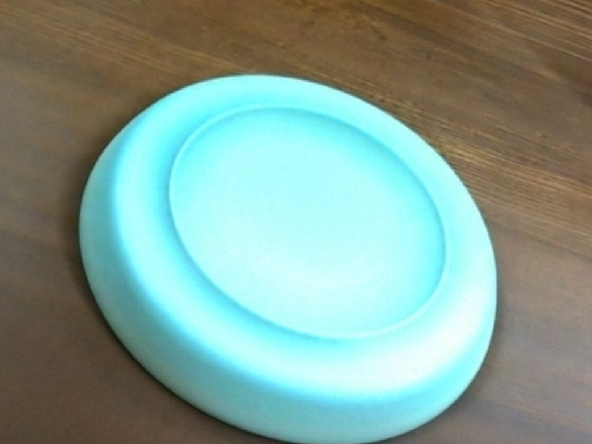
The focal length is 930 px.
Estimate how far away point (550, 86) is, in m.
0.56
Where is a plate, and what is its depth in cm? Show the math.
Location: (334, 244)
Endpoints: (96, 163), (484, 356)
Size in the image = sqrt((484 - 96)^2 + (356 - 163)^2) = 433 px
True size: about 17.3 cm
Depth = focal length * true size / size in the image = 930 * 17.3 / 433 = 37.2 cm
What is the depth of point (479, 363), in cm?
38.0
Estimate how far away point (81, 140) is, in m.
0.40
